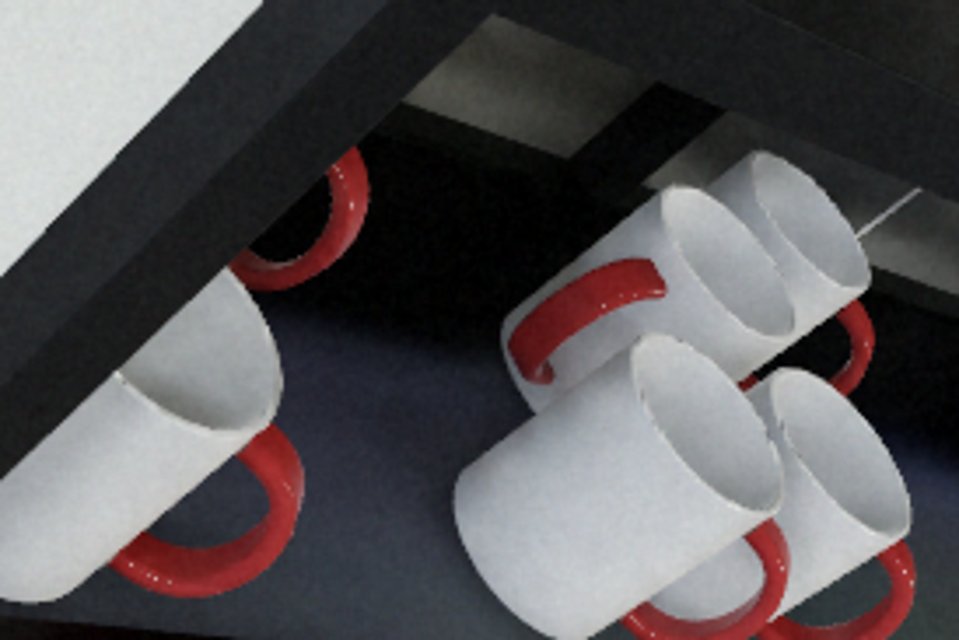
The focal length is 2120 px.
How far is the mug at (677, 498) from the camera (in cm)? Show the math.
Real span ≈ 11.9 cm
Endpoints: (520, 618), (766, 431)
Span in the image = √((766 − 520)² + (618 − 431)²) = 309 px
Distance = focal length × real span / span in the image = 2120 × 11.9 / 309 = 81.6 cm
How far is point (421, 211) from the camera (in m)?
0.951
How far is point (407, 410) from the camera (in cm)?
84.6
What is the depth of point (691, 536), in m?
0.772
